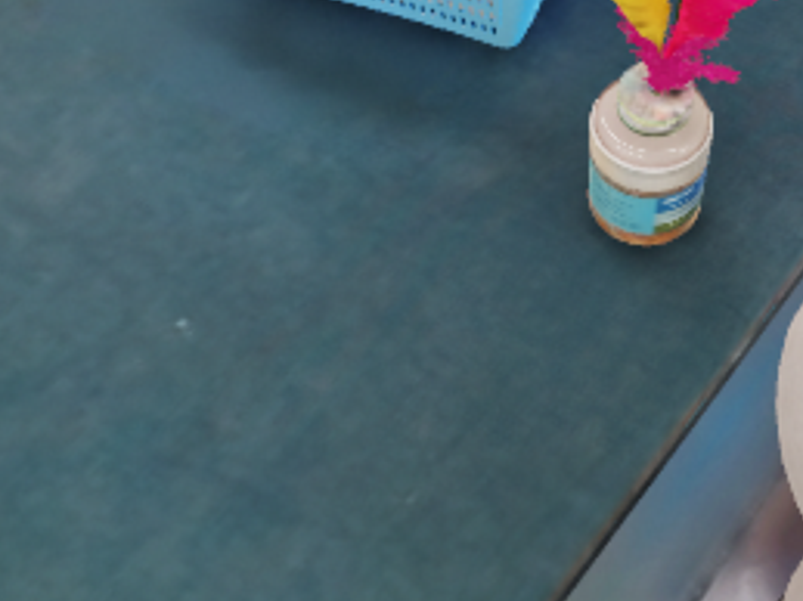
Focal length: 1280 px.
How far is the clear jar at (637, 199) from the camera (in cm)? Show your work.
Physical span: about 6.4 cm
Edges: (589, 193), (700, 208)
Span in the image = sqrt((700 - 589)^2 + (208 - 193)^2) = 112 px
Distance = focal length * physical span / span in the image = 1280 * 6.4 / 112 = 73.1 cm
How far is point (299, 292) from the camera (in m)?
0.73
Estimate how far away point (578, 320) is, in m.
0.72
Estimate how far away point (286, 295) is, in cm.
73.1
